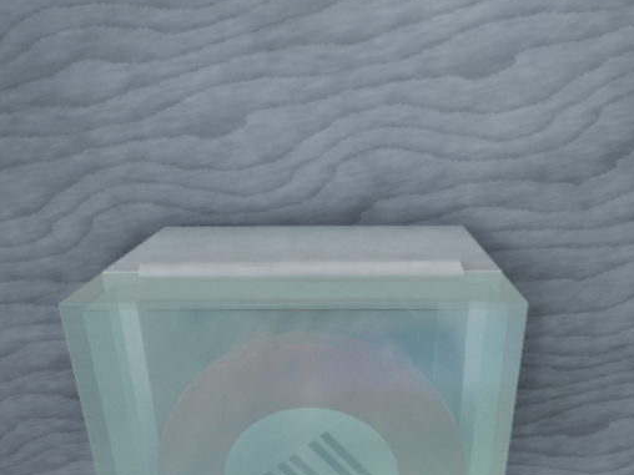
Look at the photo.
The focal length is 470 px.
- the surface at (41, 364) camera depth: 14 centimeters
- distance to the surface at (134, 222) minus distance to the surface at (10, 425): -2 centimeters
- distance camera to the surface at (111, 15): 11 centimeters
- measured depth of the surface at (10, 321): 13 centimeters
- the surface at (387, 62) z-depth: 11 centimeters
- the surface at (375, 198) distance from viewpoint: 12 centimeters
